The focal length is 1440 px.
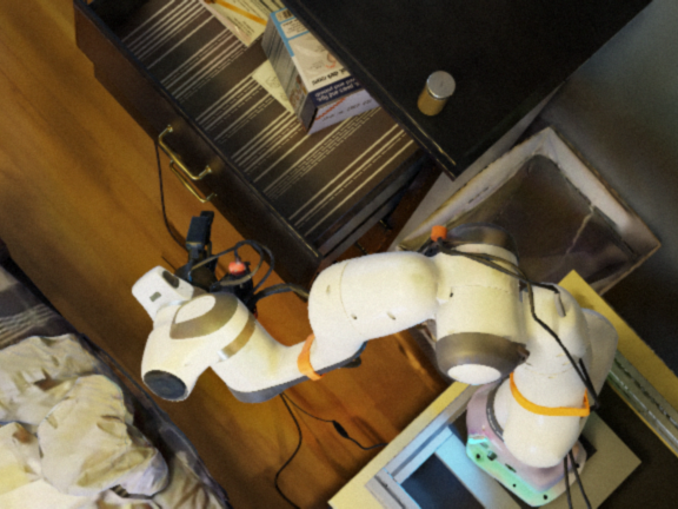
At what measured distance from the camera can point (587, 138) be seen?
2.986 meters

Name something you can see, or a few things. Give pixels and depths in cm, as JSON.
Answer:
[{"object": "furniture", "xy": [241, 126], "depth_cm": 248.4}, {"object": "leaflet", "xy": [268, 73], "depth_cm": 251.4}]

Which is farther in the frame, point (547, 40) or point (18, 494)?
point (18, 494)

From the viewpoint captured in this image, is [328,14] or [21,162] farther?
[21,162]

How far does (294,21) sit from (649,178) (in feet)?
2.914

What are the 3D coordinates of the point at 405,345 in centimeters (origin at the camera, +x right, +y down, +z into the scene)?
(15.9, 21.8, 345.6)

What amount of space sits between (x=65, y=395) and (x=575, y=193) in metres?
1.220

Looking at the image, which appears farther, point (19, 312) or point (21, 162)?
point (21, 162)

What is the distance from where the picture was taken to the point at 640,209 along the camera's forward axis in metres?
3.015

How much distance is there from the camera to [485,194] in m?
3.132

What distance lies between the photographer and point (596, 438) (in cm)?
251.3

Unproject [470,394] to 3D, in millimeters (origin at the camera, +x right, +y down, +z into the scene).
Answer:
(227, 241, 2500)

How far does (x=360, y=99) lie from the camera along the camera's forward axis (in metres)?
2.429

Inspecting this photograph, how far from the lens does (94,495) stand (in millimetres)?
2592

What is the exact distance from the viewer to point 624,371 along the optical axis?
2.568 m

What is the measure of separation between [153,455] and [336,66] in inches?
30.43

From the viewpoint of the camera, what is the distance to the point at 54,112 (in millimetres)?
3473

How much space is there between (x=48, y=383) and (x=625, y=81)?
1209 millimetres
